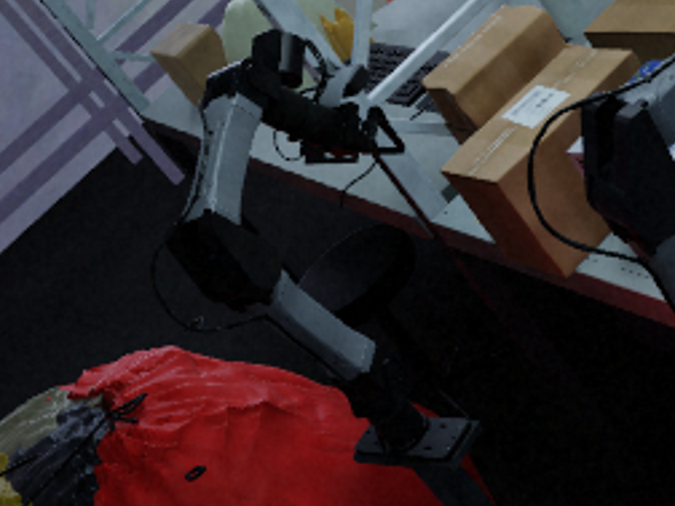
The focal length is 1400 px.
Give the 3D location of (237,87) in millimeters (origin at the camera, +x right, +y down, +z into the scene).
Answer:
(-127, -210, 1799)

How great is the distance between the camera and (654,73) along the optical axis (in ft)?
4.180

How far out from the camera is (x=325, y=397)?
2.662m

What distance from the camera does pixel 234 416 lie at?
242.7 cm

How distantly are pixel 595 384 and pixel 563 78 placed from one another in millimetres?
1172

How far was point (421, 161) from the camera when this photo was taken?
2.649 meters

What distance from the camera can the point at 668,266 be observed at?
131.1cm

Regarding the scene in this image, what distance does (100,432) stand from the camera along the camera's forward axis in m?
2.552

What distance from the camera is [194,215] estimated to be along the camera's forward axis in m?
1.739

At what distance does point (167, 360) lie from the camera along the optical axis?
8.710ft

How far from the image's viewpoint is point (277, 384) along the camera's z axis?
267.3 centimetres

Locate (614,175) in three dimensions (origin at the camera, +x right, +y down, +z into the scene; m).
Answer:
(0.257, -0.072, 1.302)

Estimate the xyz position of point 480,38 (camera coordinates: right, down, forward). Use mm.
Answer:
(234, -348, 2305)
